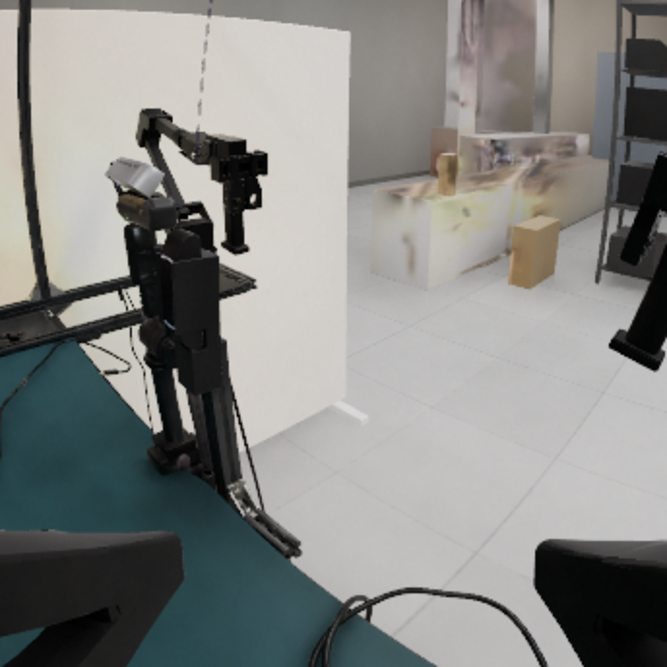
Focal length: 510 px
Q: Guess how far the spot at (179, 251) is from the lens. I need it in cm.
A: 34.9 centimetres
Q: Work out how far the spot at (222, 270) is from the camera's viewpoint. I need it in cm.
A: 100.2 centimetres
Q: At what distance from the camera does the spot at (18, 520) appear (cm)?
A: 40.6 centimetres
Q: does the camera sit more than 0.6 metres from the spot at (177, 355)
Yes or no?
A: no
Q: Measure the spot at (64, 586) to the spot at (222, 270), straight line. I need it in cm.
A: 97.5 centimetres
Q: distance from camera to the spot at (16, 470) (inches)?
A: 18.4 inches
